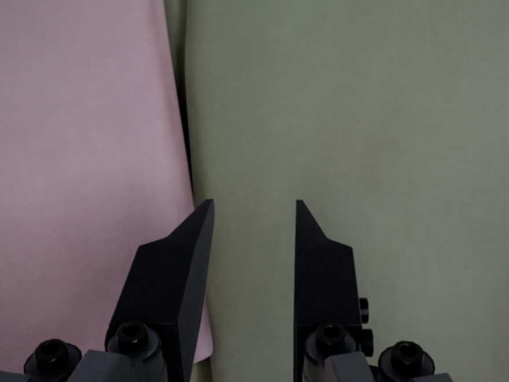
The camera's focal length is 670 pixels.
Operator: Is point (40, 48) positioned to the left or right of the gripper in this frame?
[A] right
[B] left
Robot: B
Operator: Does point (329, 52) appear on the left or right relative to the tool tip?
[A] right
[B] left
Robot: A
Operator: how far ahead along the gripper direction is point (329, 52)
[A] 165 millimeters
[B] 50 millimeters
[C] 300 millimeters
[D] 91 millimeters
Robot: D
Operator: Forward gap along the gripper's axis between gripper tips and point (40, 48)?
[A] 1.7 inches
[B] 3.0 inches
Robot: B
